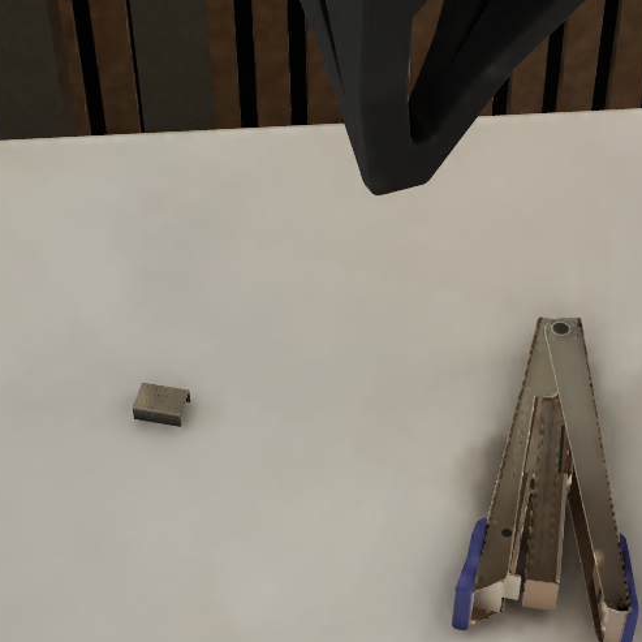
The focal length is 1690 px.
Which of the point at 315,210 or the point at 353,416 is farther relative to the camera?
the point at 315,210

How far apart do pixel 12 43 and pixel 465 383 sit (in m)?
0.651

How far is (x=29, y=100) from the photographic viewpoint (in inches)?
41.43

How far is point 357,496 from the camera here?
1.352 ft

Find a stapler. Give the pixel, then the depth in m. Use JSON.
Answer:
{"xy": [559, 456], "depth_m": 0.403}

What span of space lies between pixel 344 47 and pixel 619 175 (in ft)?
0.628

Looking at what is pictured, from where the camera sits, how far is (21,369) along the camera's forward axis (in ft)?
1.454

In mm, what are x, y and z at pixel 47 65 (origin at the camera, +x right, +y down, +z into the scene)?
(-167, -156, 1035)

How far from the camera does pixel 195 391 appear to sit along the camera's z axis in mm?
437

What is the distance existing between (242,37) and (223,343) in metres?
1.533

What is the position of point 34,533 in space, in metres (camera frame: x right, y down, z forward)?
(-0.069, 0.051, 0.406)

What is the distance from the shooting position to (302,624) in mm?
387

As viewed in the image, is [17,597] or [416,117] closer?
[416,117]

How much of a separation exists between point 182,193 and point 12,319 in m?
0.066

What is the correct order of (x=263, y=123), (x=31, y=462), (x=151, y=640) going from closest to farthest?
(x=151, y=640), (x=31, y=462), (x=263, y=123)

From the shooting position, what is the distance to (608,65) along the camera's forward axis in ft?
6.579

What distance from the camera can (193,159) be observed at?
50.0 cm

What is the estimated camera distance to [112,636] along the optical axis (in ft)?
1.265
